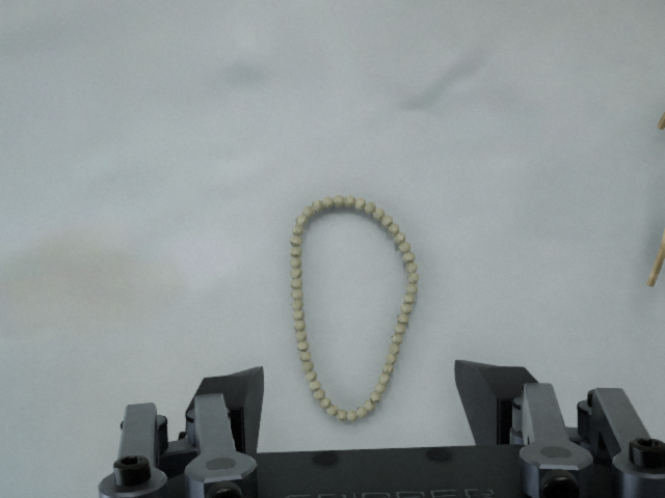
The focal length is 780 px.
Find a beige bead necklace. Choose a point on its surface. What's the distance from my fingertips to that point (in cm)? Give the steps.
Where the fingertips would meet: at (358, 367), depth ≈ 23.4 cm
Beige bead necklace: at (325, 404), depth ≈ 25.6 cm
Forward = object depth − fingertip depth = 25.6 − 23.4 = 2.2 cm
Right of the fingertips ≈ -1.0 cm
Down from the fingertips ≈ 1.5 cm
Straight-line distance = √(forward² + right² + down²) = √(2.2² + (-1.0)² + 1.5²) = 2.8 cm
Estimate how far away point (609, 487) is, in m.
0.124
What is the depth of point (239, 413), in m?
0.172
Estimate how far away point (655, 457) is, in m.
0.115
